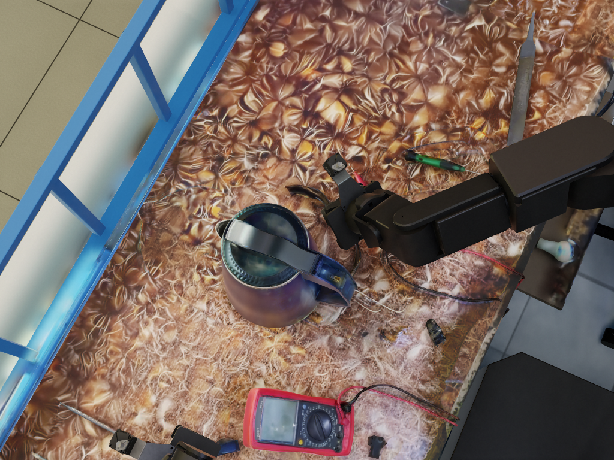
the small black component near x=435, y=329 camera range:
136 centimeters
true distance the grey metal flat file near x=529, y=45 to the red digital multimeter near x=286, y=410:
75 centimeters
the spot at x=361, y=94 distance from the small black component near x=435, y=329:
42 centimeters
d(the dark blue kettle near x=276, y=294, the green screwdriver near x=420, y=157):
38 centimeters
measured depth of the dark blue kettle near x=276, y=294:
121 centimeters
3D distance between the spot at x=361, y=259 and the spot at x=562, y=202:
35 centimeters
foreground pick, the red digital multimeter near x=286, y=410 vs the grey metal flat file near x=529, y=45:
the red digital multimeter
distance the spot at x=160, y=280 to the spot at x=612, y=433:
123 centimeters
